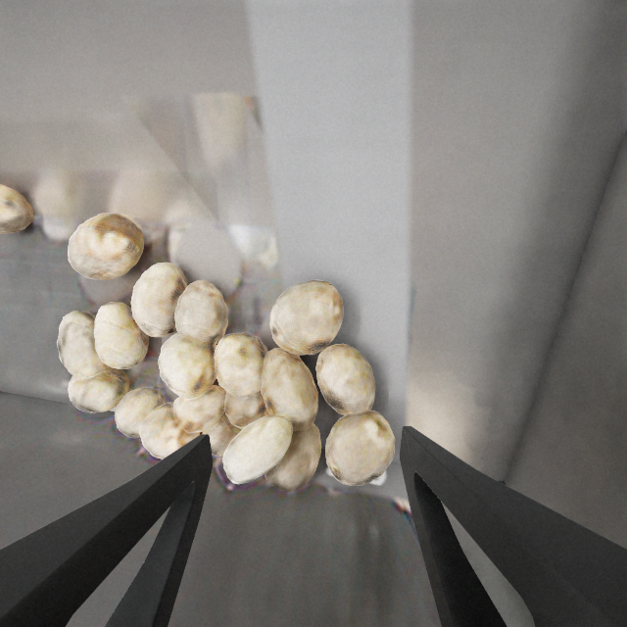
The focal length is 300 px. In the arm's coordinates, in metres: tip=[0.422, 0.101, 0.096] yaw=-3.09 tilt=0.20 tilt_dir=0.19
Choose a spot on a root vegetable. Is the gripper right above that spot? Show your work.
Root vegetable: at (301, 325)
Where the gripper would land: (343, 319)
Gap right in the image ≈ -0.023 m
Gap up in the image ≈ 0.009 m
Image right, in the arm's axes = (cos(yaw), sin(yaw)) = (cos(-3.09), sin(-3.09)) = (-0.999, -0.052)
Image up, in the arm's axes = (-sin(yaw), cos(yaw)) = (0.052, -0.999)
Move = gap right × image right + gap up × image up = -0.023 × (-0.999, -0.052) + 0.009 × (0.052, -0.999) = (0.023, -0.008) m
New position = tip + move = (0.422, 0.101) + (0.023, -0.008) = (0.445, 0.093) m
Distance to move = √(0.023² + (-0.008)²) = 0.024 m
Lined up (within 0.02 m)? 0.024 ≥ 0.02, so no
